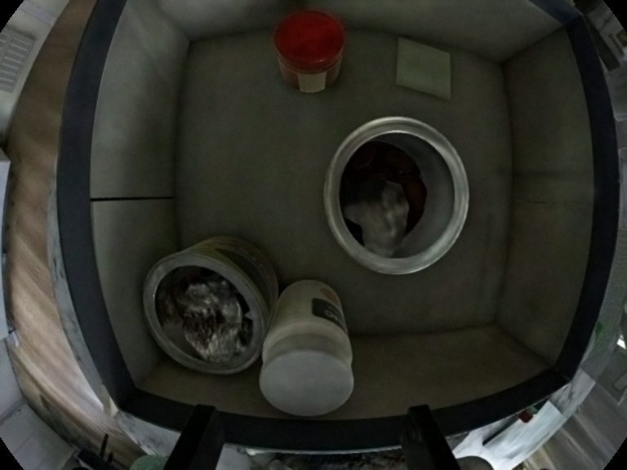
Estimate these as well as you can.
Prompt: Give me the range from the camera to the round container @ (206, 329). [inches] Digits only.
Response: 6.2

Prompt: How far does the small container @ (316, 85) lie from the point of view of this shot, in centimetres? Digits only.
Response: 16.3

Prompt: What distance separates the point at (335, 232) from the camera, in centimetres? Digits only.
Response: 13.0

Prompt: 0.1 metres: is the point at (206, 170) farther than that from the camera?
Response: Yes.

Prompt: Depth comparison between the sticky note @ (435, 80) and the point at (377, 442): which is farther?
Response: sticky note @ (435, 80)

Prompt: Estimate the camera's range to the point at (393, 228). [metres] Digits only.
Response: 0.159

